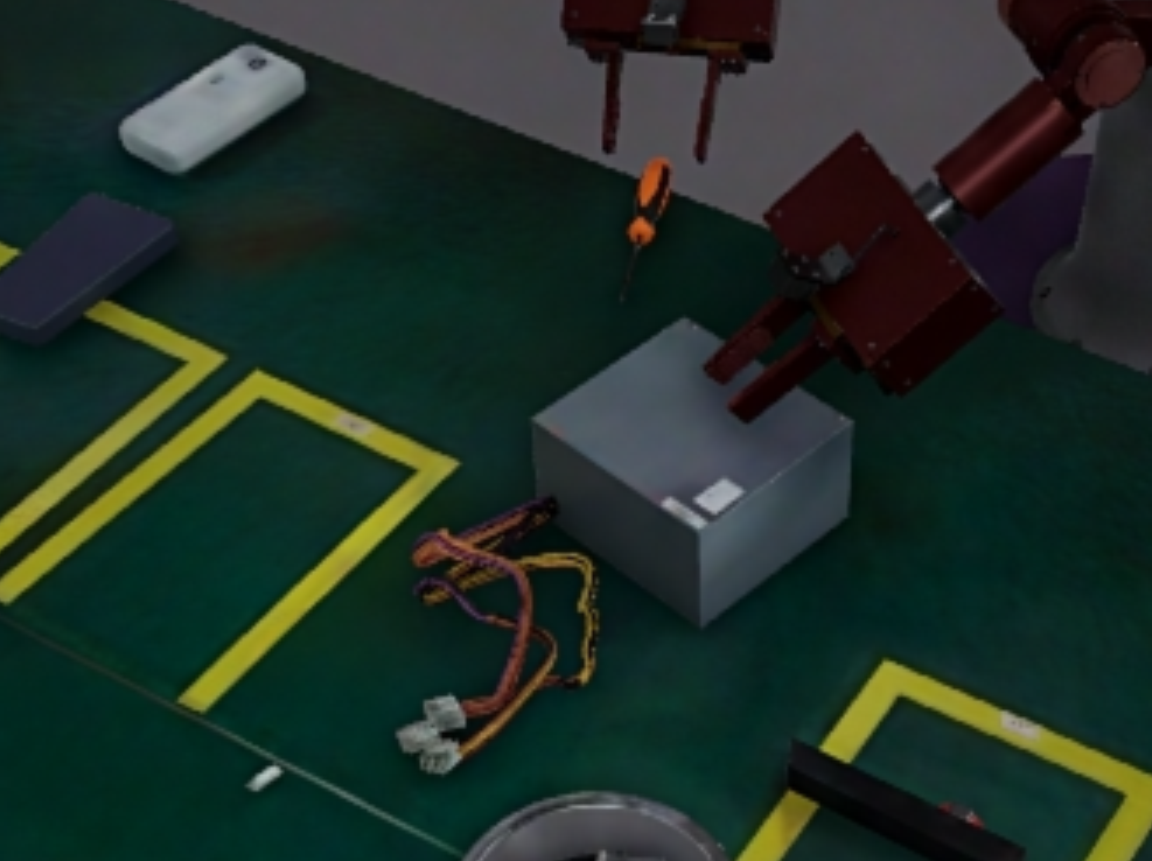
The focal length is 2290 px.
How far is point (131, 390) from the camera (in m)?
1.640
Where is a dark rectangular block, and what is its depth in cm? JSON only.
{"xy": [22, 299], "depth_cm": 168.4}
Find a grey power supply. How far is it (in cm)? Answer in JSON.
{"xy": [698, 523], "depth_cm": 140.6}
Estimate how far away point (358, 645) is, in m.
1.460
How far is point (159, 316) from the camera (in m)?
1.697
